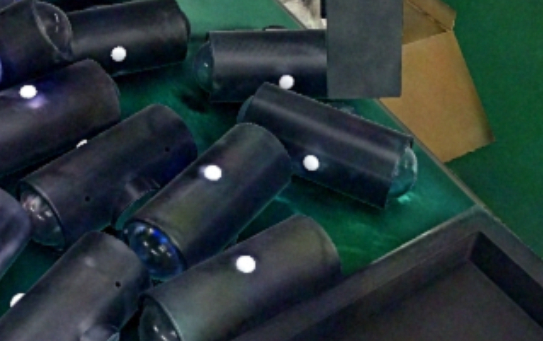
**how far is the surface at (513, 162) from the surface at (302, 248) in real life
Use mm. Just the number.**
1270

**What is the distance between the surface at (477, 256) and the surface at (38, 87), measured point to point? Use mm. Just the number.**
282

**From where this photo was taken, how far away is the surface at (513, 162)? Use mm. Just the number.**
1676

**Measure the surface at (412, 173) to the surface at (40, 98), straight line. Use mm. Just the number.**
231

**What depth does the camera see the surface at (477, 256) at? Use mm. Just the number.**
535

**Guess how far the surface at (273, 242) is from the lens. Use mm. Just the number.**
480

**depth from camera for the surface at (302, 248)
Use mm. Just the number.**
481

